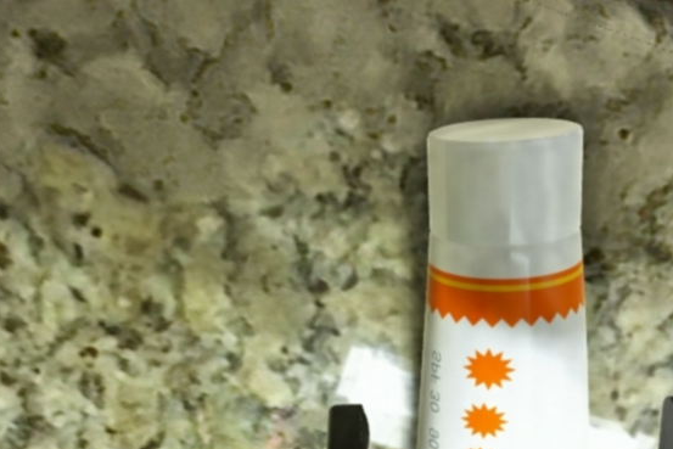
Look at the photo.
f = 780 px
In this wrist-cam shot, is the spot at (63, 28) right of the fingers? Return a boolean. false
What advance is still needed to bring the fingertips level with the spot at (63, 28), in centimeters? 3.9 cm
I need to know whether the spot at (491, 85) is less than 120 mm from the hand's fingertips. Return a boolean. true
